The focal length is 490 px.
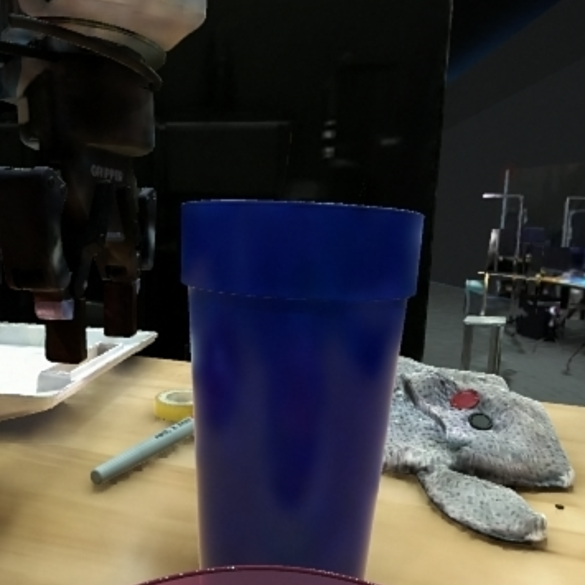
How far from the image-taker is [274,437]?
15.2cm

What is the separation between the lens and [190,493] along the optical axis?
0.263 m

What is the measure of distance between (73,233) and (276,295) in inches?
7.07

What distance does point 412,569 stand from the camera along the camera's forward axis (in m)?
0.213

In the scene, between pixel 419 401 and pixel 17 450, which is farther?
pixel 419 401

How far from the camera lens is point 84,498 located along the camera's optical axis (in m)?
0.251

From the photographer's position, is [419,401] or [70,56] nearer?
[70,56]

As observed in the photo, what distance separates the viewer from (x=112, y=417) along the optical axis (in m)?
0.363

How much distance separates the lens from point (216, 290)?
0.150 metres

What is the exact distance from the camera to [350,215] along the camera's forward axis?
0.462 feet

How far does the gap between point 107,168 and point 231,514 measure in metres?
0.213

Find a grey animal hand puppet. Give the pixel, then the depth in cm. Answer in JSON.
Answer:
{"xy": [473, 440], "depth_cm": 30.7}

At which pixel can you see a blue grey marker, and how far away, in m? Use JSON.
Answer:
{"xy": [127, 455], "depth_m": 0.279}

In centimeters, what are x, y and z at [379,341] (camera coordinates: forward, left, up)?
(15.7, -2.8, -1.6)

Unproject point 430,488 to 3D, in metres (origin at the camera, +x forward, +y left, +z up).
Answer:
(0.272, -0.076, -0.108)

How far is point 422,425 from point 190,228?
0.236 meters

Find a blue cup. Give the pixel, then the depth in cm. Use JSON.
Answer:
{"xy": [256, 299], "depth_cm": 14.6}

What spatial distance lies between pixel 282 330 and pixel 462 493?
17.7cm

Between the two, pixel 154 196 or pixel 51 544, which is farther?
pixel 154 196

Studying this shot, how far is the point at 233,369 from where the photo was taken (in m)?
0.153
